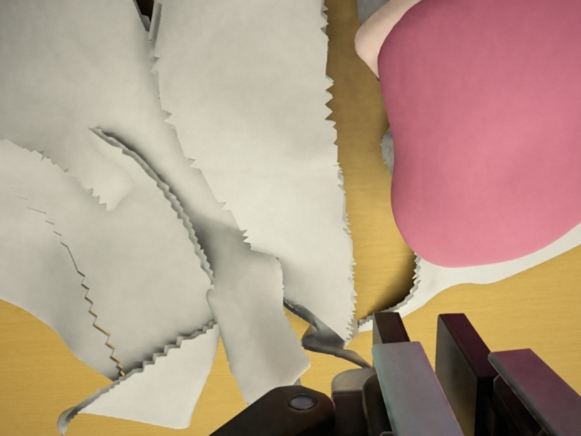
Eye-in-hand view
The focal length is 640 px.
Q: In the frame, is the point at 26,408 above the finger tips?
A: No.
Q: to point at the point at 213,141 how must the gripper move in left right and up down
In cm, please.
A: Approximately 7.1 centimetres to the left and 3.8 centimetres up.
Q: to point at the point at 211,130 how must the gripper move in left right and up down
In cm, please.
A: Approximately 7.1 centimetres to the left and 4.3 centimetres up.
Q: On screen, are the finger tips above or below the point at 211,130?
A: The finger tips appear below the point at 211,130 in the frame.
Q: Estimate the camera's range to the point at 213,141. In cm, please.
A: Around 30.0 centimetres.
